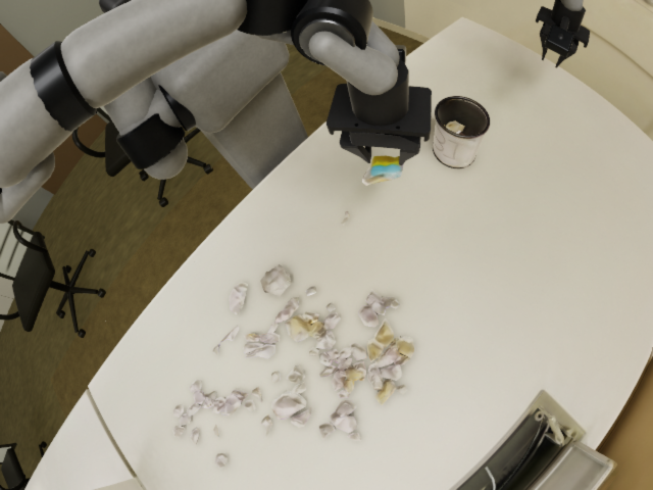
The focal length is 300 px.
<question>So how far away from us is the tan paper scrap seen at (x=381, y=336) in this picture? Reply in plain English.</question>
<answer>Its depth is about 42.9 cm.</answer>
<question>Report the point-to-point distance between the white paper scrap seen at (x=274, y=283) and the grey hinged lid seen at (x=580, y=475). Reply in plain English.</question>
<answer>Roughly 59.6 cm.</answer>
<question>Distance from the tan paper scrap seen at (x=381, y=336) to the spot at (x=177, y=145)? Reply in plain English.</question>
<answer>About 41.2 cm apart.</answer>
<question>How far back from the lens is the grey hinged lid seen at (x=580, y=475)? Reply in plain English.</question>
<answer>24.0 cm or so.</answer>
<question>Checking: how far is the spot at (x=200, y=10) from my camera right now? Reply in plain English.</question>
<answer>The spot at (x=200, y=10) sits about 13.6 cm away.</answer>
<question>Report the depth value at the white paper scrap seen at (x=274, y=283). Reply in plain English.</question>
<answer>Approximately 48.1 cm.</answer>
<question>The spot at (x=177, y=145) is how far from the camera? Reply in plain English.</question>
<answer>Maybe 38.7 cm.</answer>
